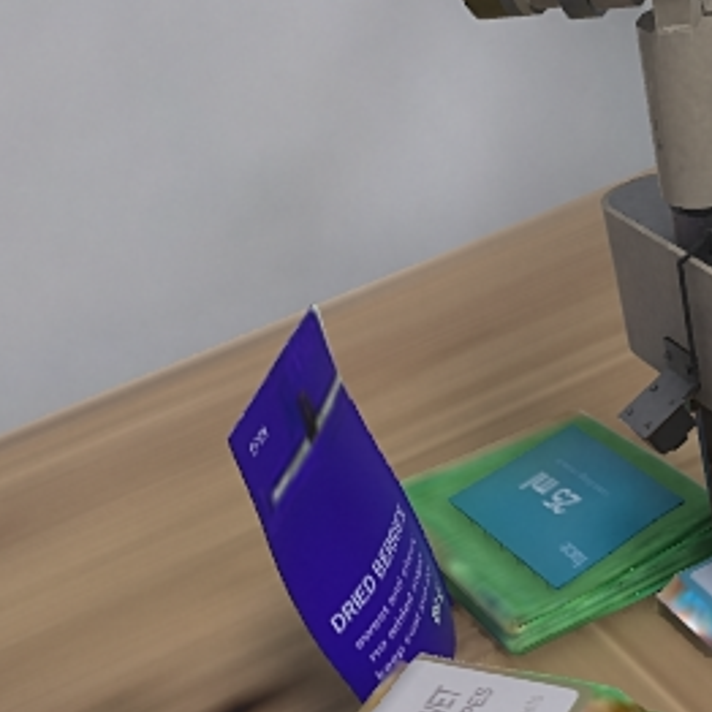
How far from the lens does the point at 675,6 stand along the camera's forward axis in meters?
0.655

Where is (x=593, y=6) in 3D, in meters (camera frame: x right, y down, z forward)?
(0.100, -0.145, 0.672)

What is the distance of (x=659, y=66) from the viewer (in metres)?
0.672

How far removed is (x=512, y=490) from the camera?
909mm

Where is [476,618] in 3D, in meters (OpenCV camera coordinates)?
(0.065, 0.143, 0.858)

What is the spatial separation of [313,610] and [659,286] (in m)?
0.225

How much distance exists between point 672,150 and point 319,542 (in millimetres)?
250

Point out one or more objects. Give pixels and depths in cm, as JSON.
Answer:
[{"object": "purple bag", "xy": [322, 512], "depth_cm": 77.4}]

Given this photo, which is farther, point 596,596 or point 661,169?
point 596,596

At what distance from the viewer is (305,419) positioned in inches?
30.50

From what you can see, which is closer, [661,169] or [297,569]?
[661,169]

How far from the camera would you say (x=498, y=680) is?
2.128 feet

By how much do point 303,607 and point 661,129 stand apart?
276 mm

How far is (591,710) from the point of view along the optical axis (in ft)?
2.029

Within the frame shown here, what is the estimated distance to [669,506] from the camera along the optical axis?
85.6 cm

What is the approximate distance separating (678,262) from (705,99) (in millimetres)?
73

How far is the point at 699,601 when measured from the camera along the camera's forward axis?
2.642 feet
